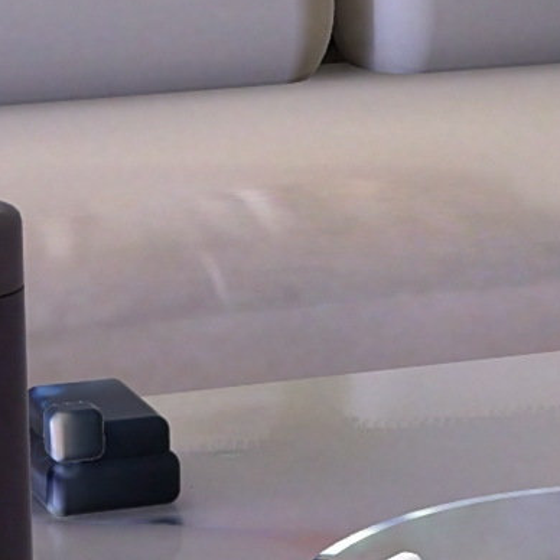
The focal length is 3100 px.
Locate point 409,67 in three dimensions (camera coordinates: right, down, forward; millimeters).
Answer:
(128, -211, 3072)

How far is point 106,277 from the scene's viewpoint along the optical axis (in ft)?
8.000

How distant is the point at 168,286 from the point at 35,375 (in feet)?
0.420

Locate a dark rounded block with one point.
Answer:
(93, 453)

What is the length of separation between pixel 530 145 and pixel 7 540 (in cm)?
138.0

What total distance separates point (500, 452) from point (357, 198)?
91.3 cm

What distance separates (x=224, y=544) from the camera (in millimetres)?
1544

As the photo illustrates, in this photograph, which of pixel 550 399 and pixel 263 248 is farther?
pixel 263 248

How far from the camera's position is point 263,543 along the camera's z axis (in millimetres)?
1546

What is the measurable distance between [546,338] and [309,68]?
560 millimetres

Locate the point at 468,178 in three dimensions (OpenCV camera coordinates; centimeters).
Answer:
(16.1, -8.7, 265.1)

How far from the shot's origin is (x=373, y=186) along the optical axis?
2620mm

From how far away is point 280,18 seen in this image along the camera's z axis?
9.789 ft

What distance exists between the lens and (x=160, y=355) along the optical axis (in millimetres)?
2451

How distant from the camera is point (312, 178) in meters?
2.639

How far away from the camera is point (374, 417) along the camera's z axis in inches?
69.42
